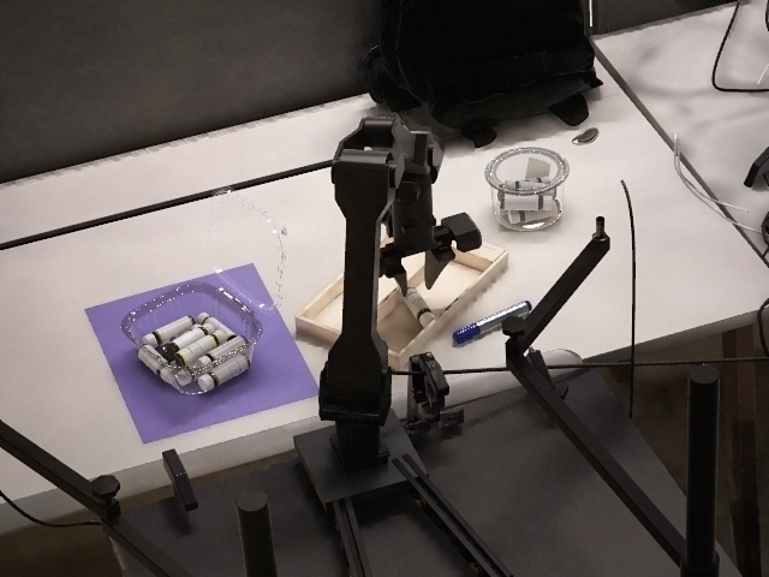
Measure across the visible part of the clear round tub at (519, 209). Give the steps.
True size ≈ 10.7 cm
Opposite edges: (492, 201), (563, 190)
Size in the image = sqrt((563 - 492)^2 + (201 - 190)^2) = 72 px
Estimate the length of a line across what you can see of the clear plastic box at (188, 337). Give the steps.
True size ≈ 16.0 cm
Opposite edges: (150, 362), (243, 301)
Size in the image = sqrt((243 - 150)^2 + (362 - 301)^2) = 111 px
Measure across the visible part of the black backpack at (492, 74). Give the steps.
True size ≈ 37.2 cm
Opposite edges: (364, 74), (595, 74)
Size in the image = 595 - 364 = 231 px
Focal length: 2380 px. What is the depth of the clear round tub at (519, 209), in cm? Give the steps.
Distance = focal length * true size / size in the image = 2380 * 10.7 / 72 = 353.7 cm
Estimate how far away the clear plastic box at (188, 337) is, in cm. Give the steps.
Distance = focal length * true size / size in the image = 2380 * 16.0 / 111 = 343.1 cm
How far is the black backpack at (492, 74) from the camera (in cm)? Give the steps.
Distance = focal length * true size / size in the image = 2380 * 37.2 / 231 = 383.3 cm
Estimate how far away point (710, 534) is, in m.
2.633
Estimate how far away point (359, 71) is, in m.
3.877
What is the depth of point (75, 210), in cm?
369.2
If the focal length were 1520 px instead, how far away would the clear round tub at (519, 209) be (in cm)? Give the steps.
Distance = focal length * true size / size in the image = 1520 * 10.7 / 72 = 225.9 cm
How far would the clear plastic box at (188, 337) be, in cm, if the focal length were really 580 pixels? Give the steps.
Distance = focal length * true size / size in the image = 580 * 16.0 / 111 = 83.6 cm
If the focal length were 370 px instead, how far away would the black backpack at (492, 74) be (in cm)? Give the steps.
Distance = focal length * true size / size in the image = 370 * 37.2 / 231 = 59.6 cm
